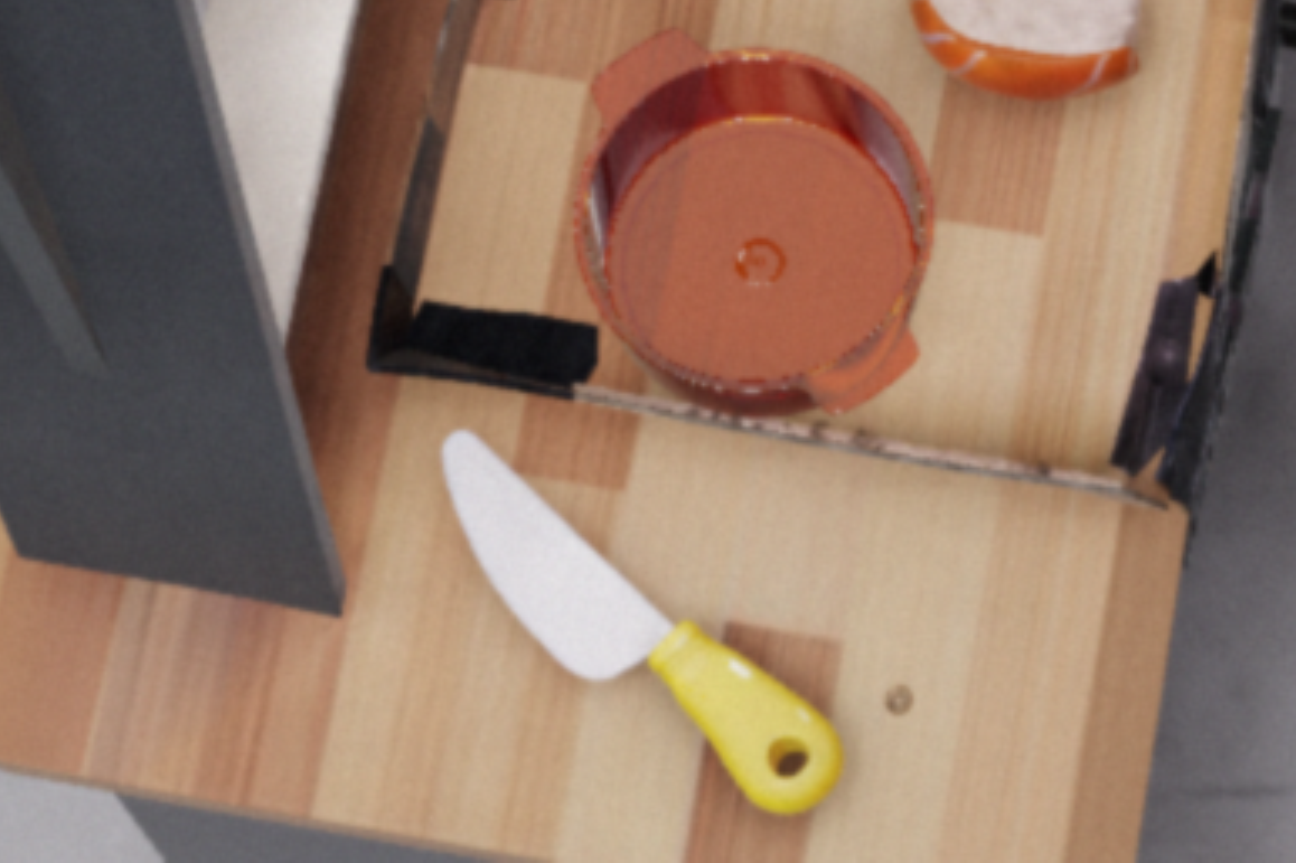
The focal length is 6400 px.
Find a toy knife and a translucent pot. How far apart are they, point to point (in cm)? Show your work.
Toy knife: pixel (575, 612), depth ≈ 153.6 cm
Translucent pot: pixel (820, 216), depth ≈ 156.7 cm
Offset in the image plane ≈ 11.2 cm
Depth offset = 156.7 - 153.6 = 3.1 cm
Distance = sqrt(offset in the image plane^2 + depth offset^2) = sqrt(11.2^2 + 3.1^2) = 11.6 cm
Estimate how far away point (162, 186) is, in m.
1.285
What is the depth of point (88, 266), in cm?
133.8
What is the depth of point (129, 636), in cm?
154.8
